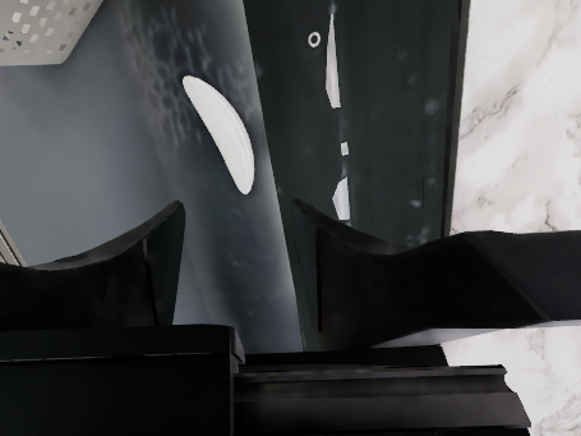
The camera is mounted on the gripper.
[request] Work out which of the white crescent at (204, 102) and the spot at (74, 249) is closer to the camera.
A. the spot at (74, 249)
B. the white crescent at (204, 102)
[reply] B.
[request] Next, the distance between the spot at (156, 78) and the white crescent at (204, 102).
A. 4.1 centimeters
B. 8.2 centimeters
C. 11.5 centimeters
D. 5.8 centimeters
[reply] D.
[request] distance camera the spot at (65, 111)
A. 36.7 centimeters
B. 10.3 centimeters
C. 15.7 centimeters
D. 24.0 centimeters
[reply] D.
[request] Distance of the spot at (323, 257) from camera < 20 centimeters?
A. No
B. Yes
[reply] B.
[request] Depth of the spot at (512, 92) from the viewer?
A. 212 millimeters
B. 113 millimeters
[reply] A.
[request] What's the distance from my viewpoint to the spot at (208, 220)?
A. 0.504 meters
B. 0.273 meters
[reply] B.
